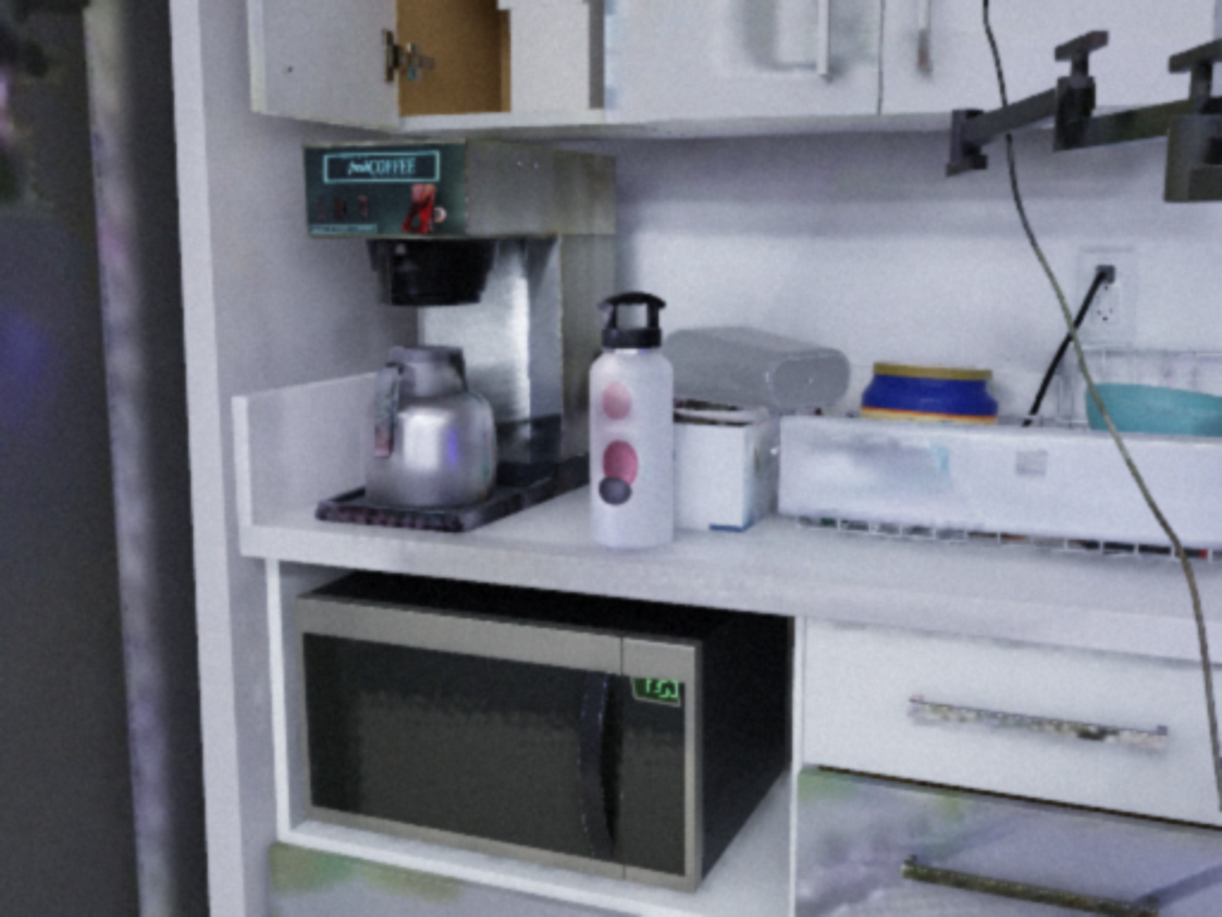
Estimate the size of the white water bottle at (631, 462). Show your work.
Real size ~ 21.4 cm
Edge pixels: (631, 348), (631, 548)
Apparent size = 548 - 348 = 200 px
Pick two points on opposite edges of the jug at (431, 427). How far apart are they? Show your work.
Real size ~ 15.6 cm
Edge pixels: (362, 427), (494, 427)
Apparent size = 494 - 362 = 132 px
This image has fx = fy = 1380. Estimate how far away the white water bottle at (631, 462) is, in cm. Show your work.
Distance = focal length * real size / apparent size = 1380 * 21.4 / 200 = 147.7 cm
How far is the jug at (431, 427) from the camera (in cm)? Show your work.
Distance = focal length * real size / apparent size = 1380 * 15.6 / 132 = 163.1 cm
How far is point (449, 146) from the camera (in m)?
1.52
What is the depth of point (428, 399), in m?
1.62
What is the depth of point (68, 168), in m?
1.56
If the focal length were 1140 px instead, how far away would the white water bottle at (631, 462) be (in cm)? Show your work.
Distance = focal length * real size / apparent size = 1140 * 21.4 / 200 = 122.0 cm
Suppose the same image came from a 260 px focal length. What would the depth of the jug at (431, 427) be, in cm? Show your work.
Distance = focal length * real size / apparent size = 260 * 15.6 / 132 = 30.7 cm
